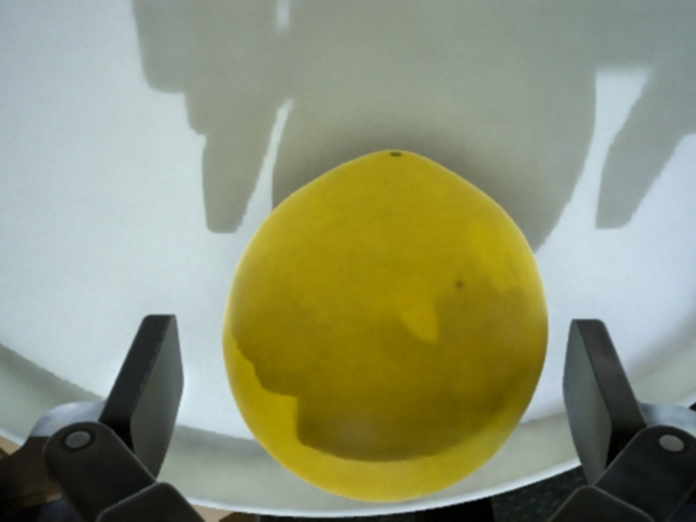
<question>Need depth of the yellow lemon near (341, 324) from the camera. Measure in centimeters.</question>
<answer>14.3cm</answer>
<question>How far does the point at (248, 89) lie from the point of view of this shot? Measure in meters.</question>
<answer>0.181m</answer>
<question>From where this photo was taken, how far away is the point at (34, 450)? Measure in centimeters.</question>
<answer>14.2cm</answer>
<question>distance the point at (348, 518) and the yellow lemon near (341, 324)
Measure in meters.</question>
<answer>1.197m</answer>
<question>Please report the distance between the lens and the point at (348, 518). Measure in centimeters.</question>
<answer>127.4cm</answer>
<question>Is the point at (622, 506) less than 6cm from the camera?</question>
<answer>No</answer>
